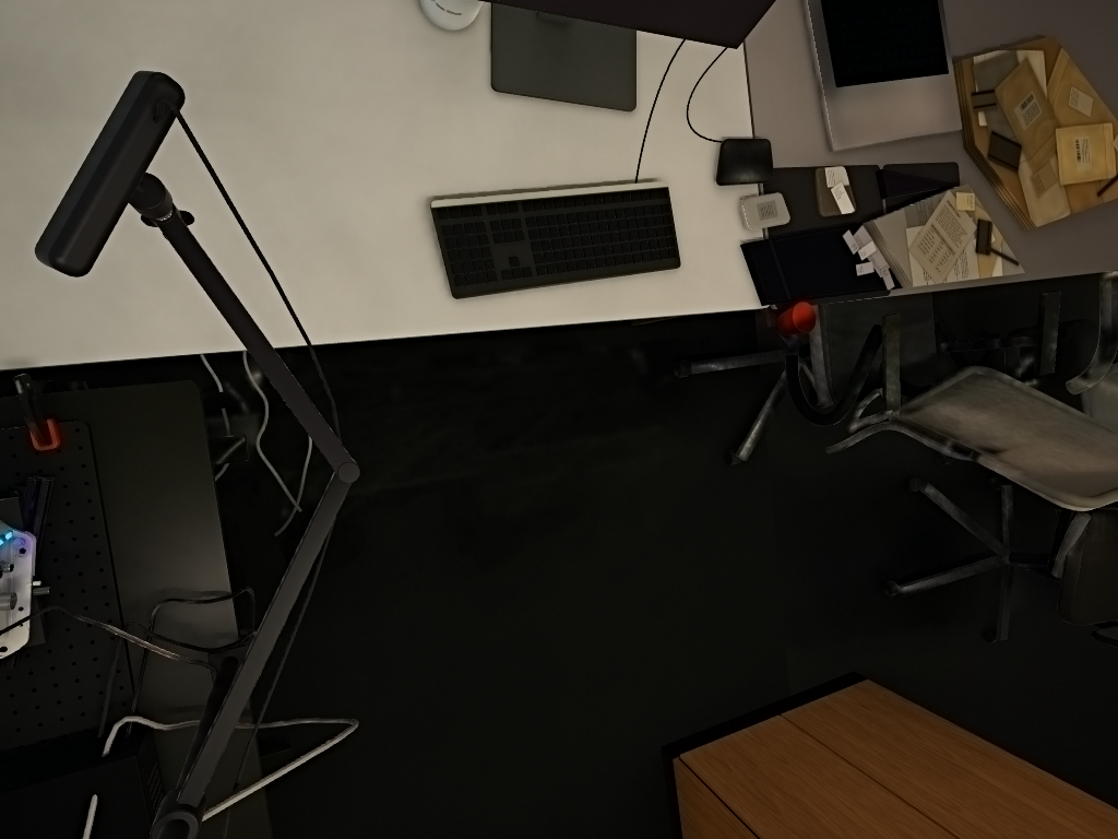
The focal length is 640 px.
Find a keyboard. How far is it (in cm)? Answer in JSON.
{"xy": [518, 241], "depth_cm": 112.7}
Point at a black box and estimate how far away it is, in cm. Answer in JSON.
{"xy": [754, 161], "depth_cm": 129.4}
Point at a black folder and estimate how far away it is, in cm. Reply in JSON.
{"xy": [812, 276], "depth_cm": 136.4}
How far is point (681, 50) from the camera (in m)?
1.249
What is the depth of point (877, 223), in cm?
140.0
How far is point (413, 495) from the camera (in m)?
1.932
